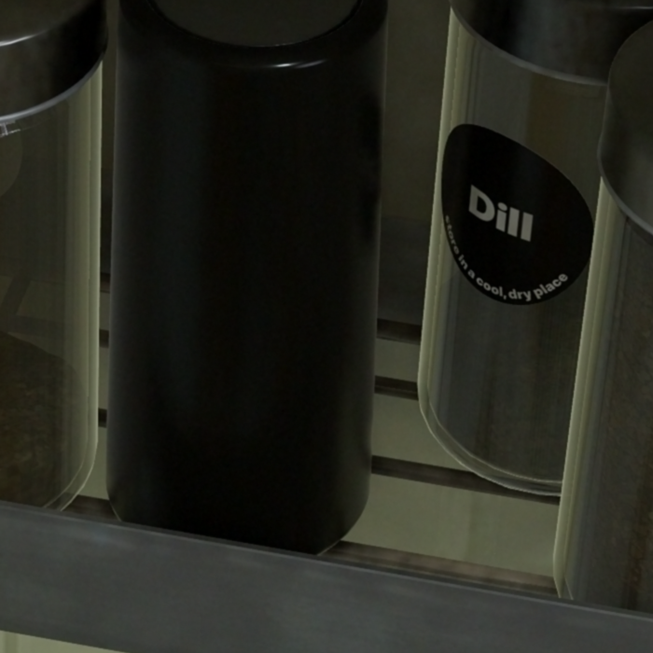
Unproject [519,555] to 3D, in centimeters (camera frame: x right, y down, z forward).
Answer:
(3.3, 4.0, 59.7)

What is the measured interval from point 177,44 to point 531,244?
0.222ft

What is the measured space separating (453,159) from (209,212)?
0.153ft

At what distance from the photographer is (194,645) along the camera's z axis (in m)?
0.506

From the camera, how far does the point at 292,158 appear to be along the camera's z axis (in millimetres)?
466

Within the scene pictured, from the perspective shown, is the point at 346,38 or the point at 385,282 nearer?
the point at 346,38

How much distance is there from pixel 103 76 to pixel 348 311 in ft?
0.277

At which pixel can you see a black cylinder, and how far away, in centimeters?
(291, 356), 48.7 centimeters

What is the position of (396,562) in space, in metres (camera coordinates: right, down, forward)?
(0.011, 0.036, 0.519)

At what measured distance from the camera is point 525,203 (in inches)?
19.39

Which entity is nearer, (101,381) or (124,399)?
(124,399)

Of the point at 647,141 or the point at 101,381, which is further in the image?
the point at 101,381

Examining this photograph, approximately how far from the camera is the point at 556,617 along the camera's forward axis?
19.21 inches

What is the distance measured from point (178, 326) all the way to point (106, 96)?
8.1 cm

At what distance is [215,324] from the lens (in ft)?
1.582

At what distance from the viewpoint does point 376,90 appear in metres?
0.471

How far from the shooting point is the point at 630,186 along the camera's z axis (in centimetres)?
45.1

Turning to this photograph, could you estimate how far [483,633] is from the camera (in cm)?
49.3
